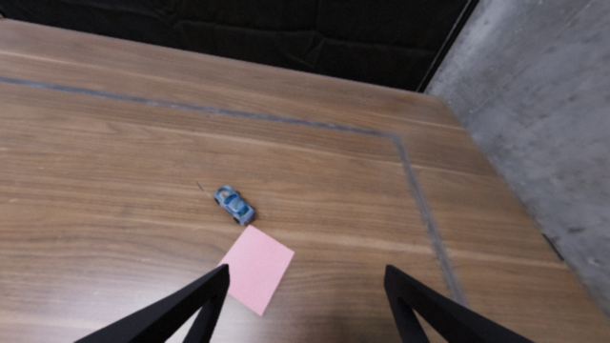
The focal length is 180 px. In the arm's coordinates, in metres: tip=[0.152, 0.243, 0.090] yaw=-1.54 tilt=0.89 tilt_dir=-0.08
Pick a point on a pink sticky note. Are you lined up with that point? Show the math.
Pink sticky note: at (255, 275)
Spot straight below the gripper: (288, 290)
Offset right in the picture ~ -0.041 m
Offset up in the picture ~ 0.014 m
Picture right, in the arm's axes = (cos(yaw), sin(yaw)) = (cos(-1.54), sin(-1.54)) = (0.031, -1.000)
Picture up, in the arm's axes = (-sin(yaw), cos(yaw)) = (1.000, 0.031)
Move = offset right * picture right + offset up * picture up = -0.041 * (0.031, -1.000) + 0.014 * (1.000, 0.031) = (0.013, 0.041) m
New position = tip + move = (0.152, 0.243) + (0.013, 0.041) = (0.165, 0.284) m
Length of the move = sqrt(0.013**2 + 0.041**2) = 0.043 m
Lined up (within 0.02 m)? 0.043 >= 0.02, so no
